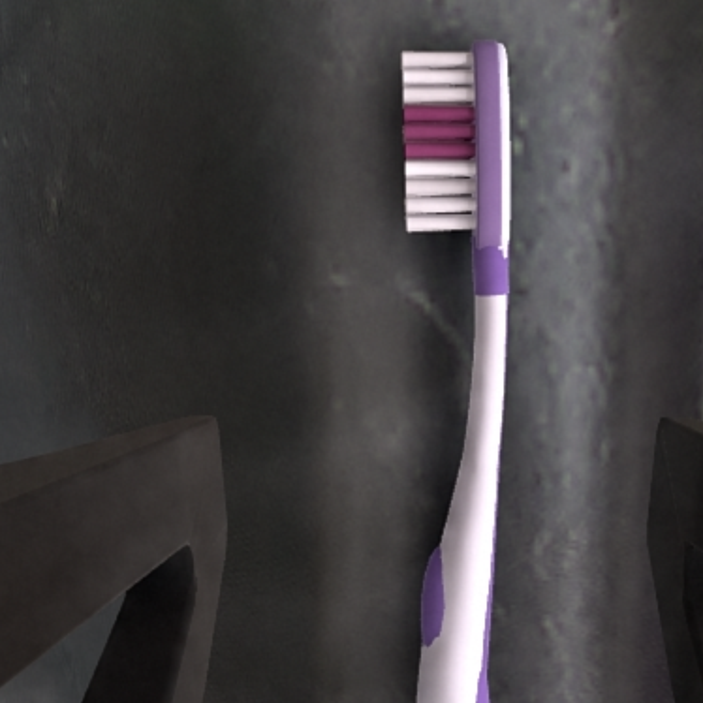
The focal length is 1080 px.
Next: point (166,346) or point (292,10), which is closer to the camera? point (292,10)
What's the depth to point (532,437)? 17.2 centimeters
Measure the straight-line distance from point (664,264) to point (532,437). 3.4 centimeters
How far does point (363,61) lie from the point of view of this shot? 16.5 centimeters
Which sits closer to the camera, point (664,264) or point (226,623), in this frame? point (664,264)
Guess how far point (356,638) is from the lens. 17.8 centimeters
